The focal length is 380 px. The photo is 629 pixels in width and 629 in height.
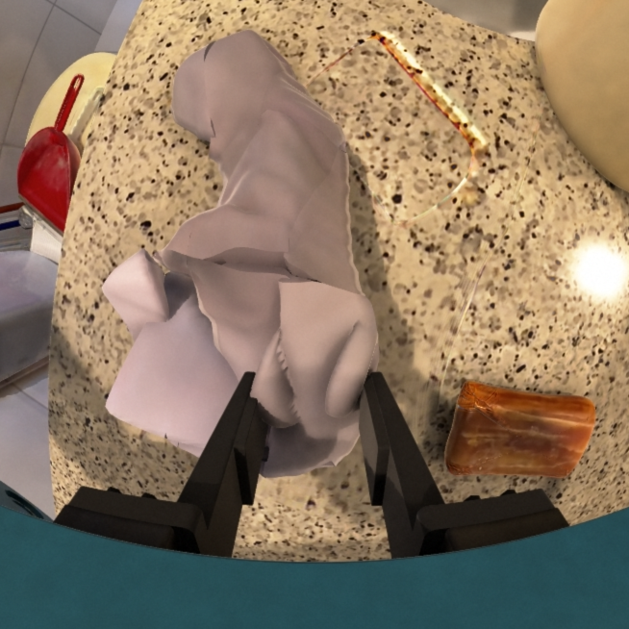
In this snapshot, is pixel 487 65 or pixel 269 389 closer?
pixel 269 389

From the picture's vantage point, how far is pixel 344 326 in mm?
123

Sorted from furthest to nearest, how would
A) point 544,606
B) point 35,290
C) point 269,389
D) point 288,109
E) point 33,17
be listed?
1. point 33,17
2. point 35,290
3. point 288,109
4. point 269,389
5. point 544,606

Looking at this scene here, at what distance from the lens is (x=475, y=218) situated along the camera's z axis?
0.211 m

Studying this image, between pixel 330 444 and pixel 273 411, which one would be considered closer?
pixel 273 411

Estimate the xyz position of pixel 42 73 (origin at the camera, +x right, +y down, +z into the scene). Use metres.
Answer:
(-0.952, -0.832, 0.897)

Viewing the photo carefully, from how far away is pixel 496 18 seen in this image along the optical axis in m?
0.294

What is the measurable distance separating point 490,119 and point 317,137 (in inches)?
4.73

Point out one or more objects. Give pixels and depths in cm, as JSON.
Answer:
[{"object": "amber brown soap bar", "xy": [507, 424], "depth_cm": 20.4}, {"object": "reddish-brown rod", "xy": [4, 209], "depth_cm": 88.9}, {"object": "lavender cloth", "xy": [273, 218], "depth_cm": 12.0}, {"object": "red dustpan", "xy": [45, 155], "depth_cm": 71.3}]

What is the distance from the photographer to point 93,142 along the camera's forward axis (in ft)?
0.761

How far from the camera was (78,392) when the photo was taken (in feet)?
0.907

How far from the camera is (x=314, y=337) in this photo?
0.120 m

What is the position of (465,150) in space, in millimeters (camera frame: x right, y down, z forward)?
(91, -99, 204)

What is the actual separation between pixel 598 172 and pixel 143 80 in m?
0.323

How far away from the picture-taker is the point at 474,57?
0.189 m

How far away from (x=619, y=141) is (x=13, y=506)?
0.353 metres

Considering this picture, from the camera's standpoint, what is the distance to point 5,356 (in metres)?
0.543

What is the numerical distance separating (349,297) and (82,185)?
23.9 centimetres
